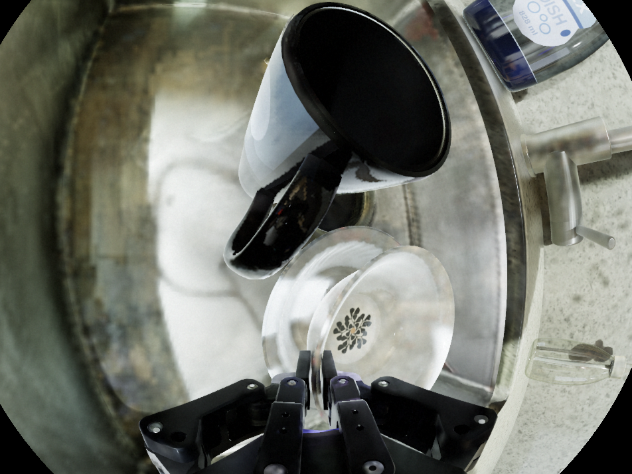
[request] If I'm the end effector, what's the offset to the clear bottle located at (544, 362) from my fingertips? Roughly is fine.
[reply] right 11 inches / down 3 inches / forward 1 inch
[request] If I'm the end effector, what's the offset to the tap mixer from my fingertips? Roughly is fine.
[reply] right 11 inches / up 3 inches / forward 1 inch
